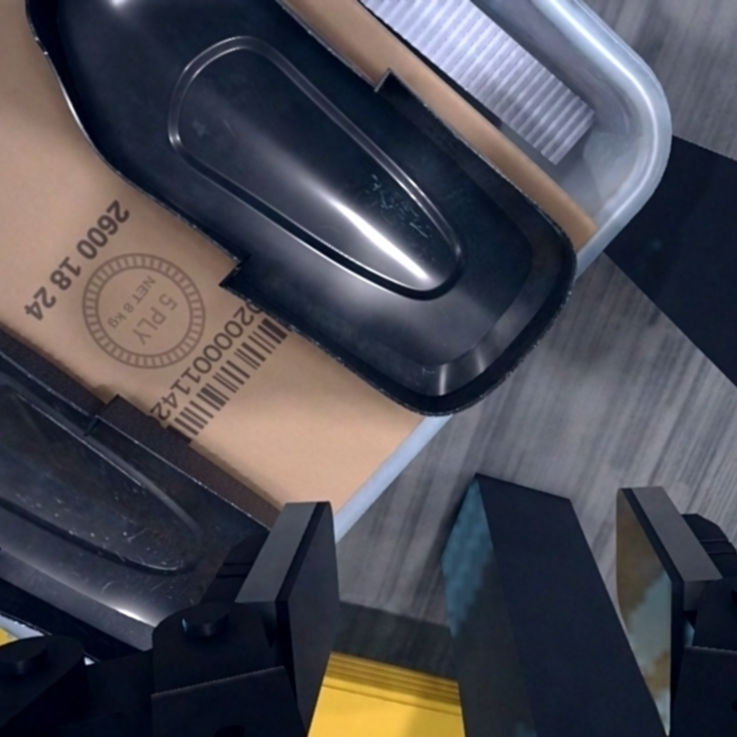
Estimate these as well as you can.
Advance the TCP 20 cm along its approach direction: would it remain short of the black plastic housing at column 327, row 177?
Yes
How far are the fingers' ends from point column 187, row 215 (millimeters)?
About 414 mm from point column 187, row 215.
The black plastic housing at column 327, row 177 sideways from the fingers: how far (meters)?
Estimate: 0.074 m left.
